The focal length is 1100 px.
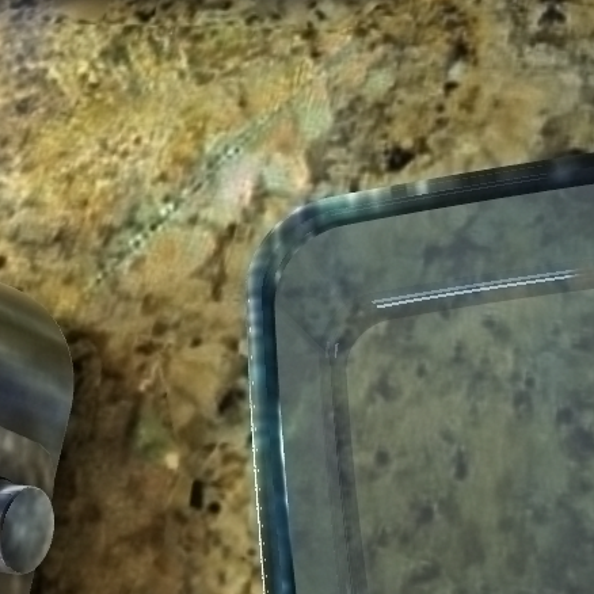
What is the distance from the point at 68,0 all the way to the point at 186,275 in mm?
149

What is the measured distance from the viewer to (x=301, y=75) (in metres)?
0.45

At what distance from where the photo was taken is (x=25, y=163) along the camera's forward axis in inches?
18.05

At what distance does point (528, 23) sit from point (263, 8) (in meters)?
0.11

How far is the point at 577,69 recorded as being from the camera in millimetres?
423

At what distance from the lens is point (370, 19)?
17.73 inches

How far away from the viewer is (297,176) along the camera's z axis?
1.412 ft

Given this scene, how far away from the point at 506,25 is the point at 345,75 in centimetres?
6.7

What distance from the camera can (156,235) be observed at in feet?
1.42

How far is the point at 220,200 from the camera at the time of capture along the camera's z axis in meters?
0.43

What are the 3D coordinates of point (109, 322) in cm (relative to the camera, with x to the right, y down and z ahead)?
(-7.2, 1.0, 42.3)

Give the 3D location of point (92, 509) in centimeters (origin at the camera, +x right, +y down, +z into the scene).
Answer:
(-7.4, 7.6, 39.7)

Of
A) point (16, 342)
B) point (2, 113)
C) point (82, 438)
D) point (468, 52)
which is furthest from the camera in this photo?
point (2, 113)

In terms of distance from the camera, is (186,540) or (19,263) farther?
(19,263)

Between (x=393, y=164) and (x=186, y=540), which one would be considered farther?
(x=393, y=164)

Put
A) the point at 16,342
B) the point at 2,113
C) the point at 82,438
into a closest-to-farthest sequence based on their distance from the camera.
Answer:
the point at 16,342
the point at 82,438
the point at 2,113

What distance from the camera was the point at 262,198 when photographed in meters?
0.43

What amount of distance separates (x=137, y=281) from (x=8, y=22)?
0.15 meters

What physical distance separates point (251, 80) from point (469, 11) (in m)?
0.09

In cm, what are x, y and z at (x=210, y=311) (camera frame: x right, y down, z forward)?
(-3.3, 0.5, 41.7)

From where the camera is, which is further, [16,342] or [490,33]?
[490,33]

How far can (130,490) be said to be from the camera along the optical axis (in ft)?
1.30

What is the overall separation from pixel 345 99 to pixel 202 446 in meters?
0.15
